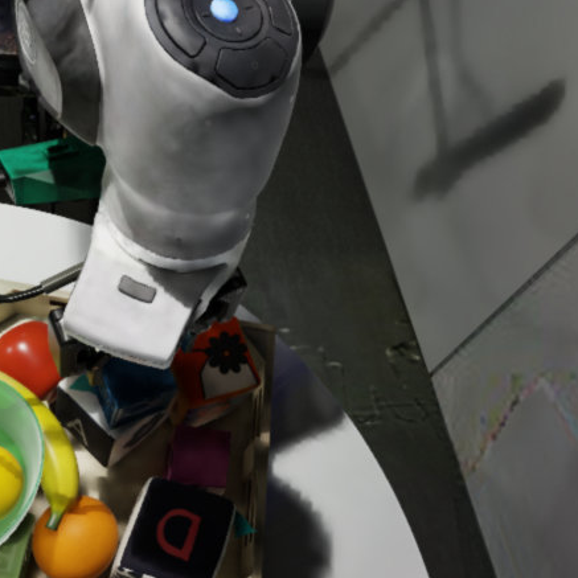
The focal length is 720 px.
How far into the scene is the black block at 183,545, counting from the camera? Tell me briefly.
Its depth is about 0.59 m.
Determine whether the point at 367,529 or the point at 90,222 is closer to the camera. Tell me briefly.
The point at 367,529 is the nearer one.
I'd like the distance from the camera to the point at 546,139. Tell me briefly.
It's about 1.28 m away.
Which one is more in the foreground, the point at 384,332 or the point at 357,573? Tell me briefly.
It looks like the point at 357,573 is nearer.
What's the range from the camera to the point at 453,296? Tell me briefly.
It's 1.59 m away.
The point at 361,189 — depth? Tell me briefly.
That's 1.96 m.
